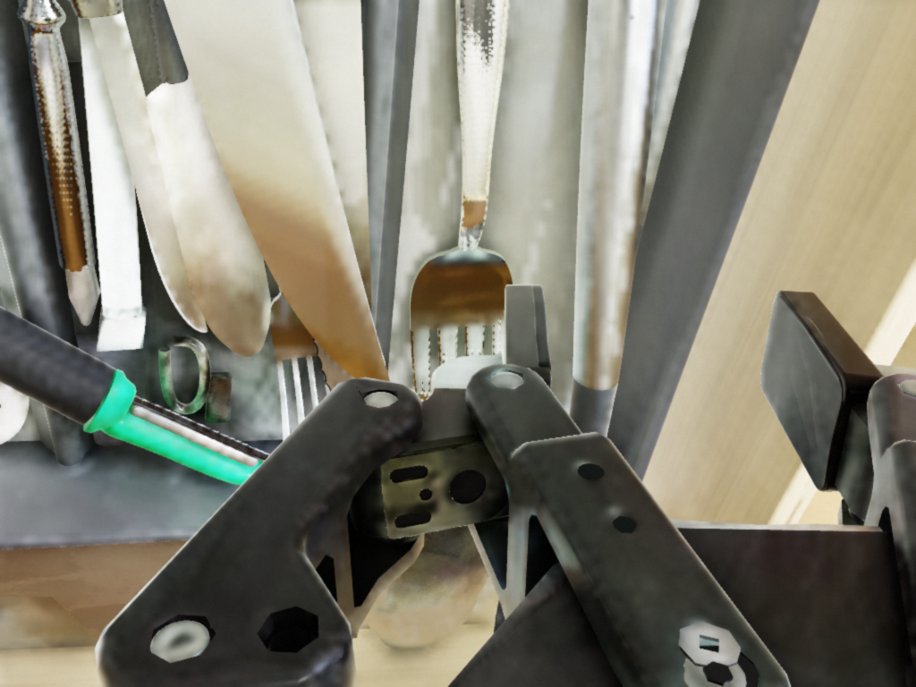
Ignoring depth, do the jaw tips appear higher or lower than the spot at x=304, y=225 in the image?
Lower
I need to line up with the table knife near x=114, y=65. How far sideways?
Left 138mm
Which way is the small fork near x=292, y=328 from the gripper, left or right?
Left
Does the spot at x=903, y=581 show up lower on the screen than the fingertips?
Yes
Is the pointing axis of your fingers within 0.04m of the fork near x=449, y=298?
No
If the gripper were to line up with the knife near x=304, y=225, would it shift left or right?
Left
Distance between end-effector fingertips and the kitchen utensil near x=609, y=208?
97mm
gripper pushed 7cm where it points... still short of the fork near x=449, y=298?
Yes
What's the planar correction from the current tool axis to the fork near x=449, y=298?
Left 47mm and down 53mm
